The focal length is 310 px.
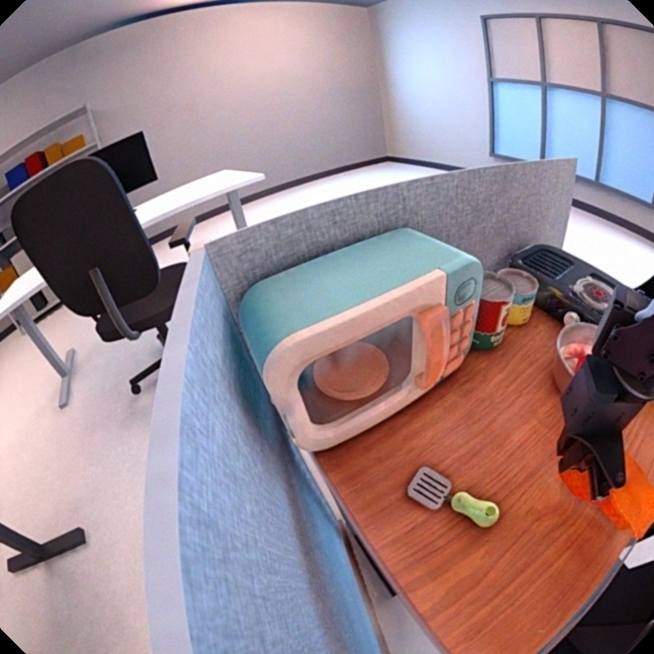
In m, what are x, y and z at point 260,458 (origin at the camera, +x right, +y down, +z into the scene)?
(-0.053, 0.104, 0.224)

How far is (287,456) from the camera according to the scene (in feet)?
1.195

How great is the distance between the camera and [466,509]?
0.211 m

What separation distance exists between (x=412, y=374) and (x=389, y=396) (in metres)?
0.033

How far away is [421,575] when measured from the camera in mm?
187

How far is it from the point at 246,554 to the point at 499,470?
24.4cm

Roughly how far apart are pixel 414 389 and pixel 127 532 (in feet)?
4.069

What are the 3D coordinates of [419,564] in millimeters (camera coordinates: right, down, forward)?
(77, 199, 194)

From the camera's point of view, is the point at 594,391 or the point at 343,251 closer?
the point at 594,391

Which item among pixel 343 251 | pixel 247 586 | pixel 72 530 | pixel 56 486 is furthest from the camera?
pixel 56 486

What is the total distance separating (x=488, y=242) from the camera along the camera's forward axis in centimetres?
42.9

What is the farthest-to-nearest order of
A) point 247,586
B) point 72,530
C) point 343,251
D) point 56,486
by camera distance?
1. point 56,486
2. point 72,530
3. point 343,251
4. point 247,586

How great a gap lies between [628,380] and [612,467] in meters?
0.054

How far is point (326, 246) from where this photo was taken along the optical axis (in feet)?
0.997

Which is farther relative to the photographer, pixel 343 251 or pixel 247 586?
pixel 343 251

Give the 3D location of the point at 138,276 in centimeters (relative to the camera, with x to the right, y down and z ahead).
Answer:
(-64.9, -17.3, 91.1)

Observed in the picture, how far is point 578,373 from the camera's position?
5.17 inches

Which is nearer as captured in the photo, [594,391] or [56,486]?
[594,391]

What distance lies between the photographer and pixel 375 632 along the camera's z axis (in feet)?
1.731

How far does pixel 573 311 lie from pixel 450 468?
0.289 metres

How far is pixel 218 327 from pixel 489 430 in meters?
0.282

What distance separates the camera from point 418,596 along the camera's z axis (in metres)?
0.172

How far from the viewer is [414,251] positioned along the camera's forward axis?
27.3cm
